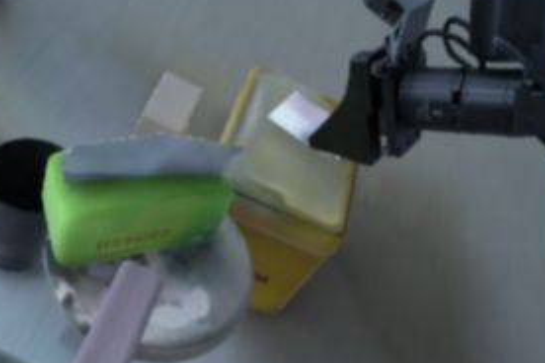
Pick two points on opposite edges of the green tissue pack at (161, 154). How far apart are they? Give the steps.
Physical span ≈ 13.2 cm
Edge pixels: (61, 160), (242, 151)
Apparent span = √((242 - 61)² + (160 - 151)²) = 181 px
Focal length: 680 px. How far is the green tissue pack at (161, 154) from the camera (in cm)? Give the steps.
Distance = focal length × physical span / apparent span = 680 × 13.2 / 181 = 49.6 cm
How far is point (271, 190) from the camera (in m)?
0.651
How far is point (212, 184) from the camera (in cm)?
52.5
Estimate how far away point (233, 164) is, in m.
0.651
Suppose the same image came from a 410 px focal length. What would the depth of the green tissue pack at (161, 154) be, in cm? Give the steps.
Distance = focal length × physical span / apparent span = 410 × 13.2 / 181 = 29.9 cm
